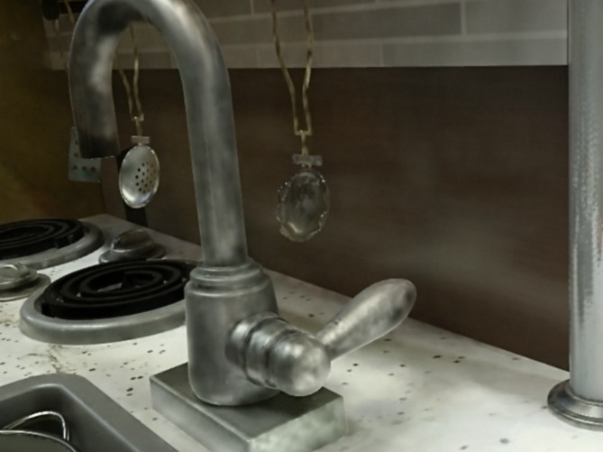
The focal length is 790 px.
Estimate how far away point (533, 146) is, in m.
0.364
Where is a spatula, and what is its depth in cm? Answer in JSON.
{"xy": [75, 174], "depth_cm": 63.3}
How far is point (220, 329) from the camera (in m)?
0.330
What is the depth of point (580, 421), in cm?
33.3
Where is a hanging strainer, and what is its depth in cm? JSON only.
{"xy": [132, 157], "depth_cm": 57.0}
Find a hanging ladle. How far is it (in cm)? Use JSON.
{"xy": [304, 189], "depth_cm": 43.0}
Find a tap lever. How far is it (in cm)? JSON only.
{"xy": [375, 312], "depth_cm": 33.2}
